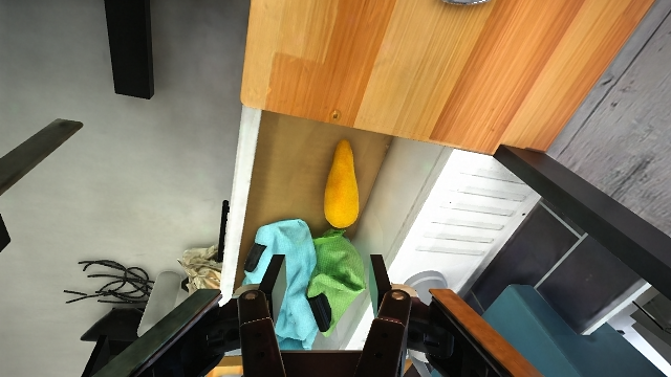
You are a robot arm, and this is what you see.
Prompt: I'm curious how wide the yellow carrot toy is.
Response: It measures about 1.3 inches.

Prompt: Give me a length estimate for the yellow carrot toy.
Response: 4.0 inches, roughly.

Prompt: Give the 3D distance separating the yellow carrot toy at column 338, row 211 and the green cloth at column 327, row 308.
Response: approx 4.5 inches

